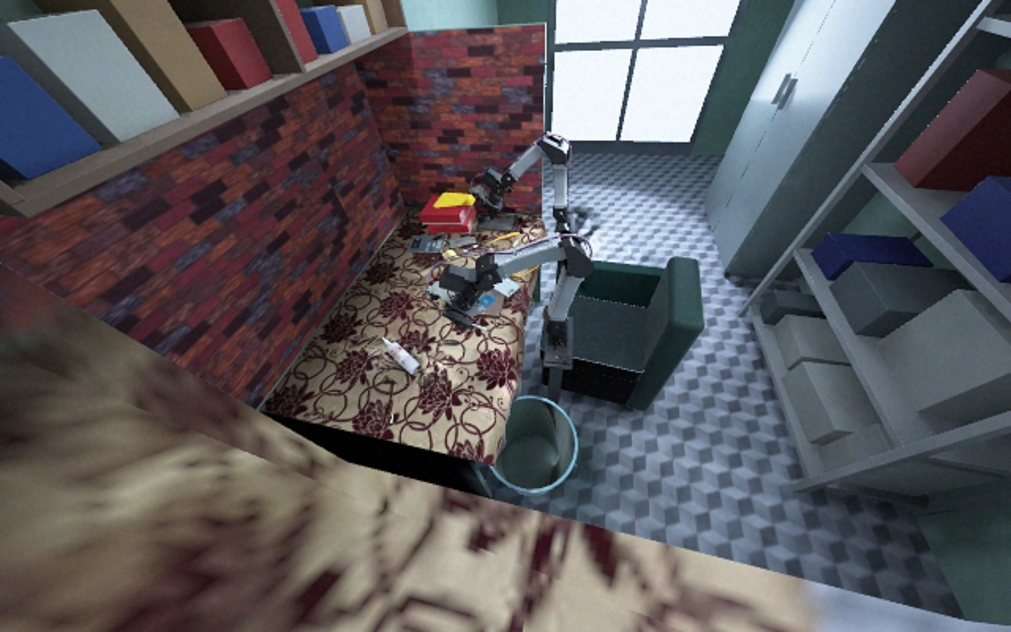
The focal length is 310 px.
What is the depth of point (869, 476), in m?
1.167
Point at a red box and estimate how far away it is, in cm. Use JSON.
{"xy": [436, 218], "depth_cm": 155.7}
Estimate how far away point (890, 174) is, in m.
1.154
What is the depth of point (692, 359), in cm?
178.0
